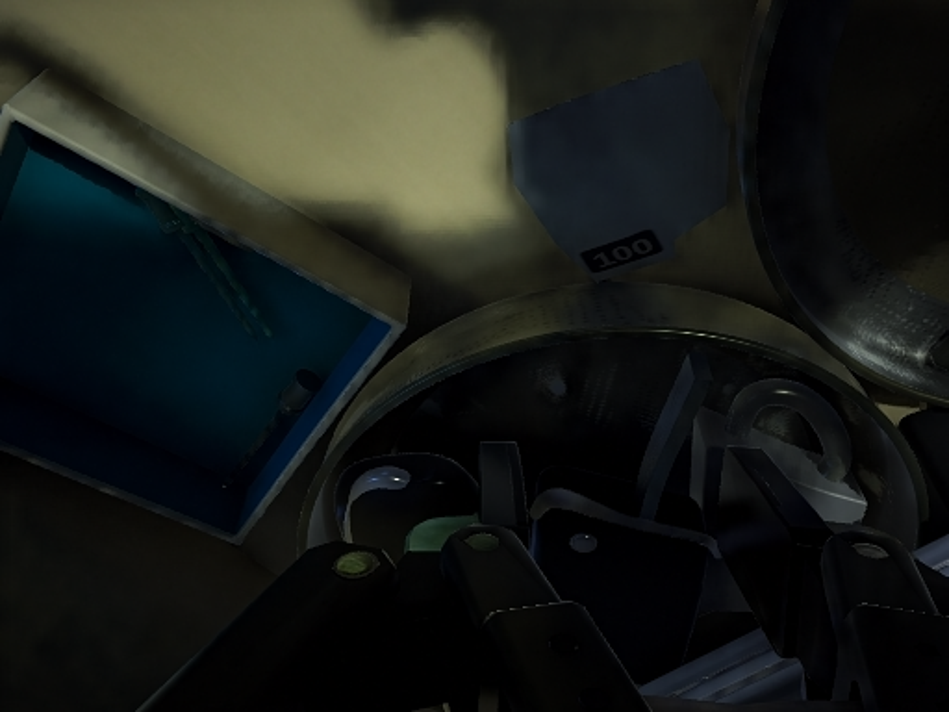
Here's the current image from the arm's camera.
Input: Teleop question: on the wrist feed, do I drive up or down to aim at the small metal pin at column 295, row 399?
Output: up
Input: Teleop question: on the wrist feed, do I drive up or down to aim at the point at column 458, row 256?
Output: up
Input: Teleop question: on the wrist feed, do I drive up or down to aim at the point at column 620, row 599?
Output: down
Input: How far in the gripper's pointing direction does the small metal pin at column 295, row 399 lie beyond the fingertips? (in centimeters)
Output: 1.0
Input: how much further does the gripper need to advance to be level with the point at column 458, row 256
(in centimeters)
Output: 0.5
Input: Which side would I find the small metal pin at column 295, row 399 on relative to my fingers, left or right?
Output: left
Input: Check whether the point at column 267, row 453 sits less than 12 centimeters away from the jaw tips. Reply YES or NO.
Output: YES.
